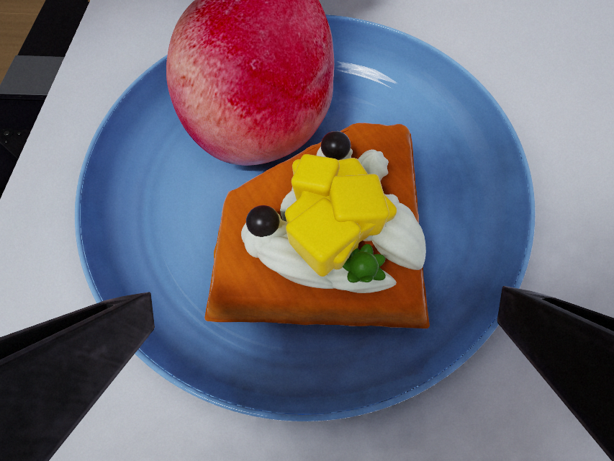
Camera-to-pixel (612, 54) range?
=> 20.4 centimetres
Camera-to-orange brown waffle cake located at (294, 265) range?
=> 10.8 centimetres
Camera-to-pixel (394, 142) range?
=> 13.5 centimetres
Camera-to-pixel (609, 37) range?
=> 21.0 centimetres
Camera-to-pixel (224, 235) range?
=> 12.3 centimetres
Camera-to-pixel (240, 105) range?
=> 12.2 centimetres
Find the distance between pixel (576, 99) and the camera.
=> 19.1 centimetres
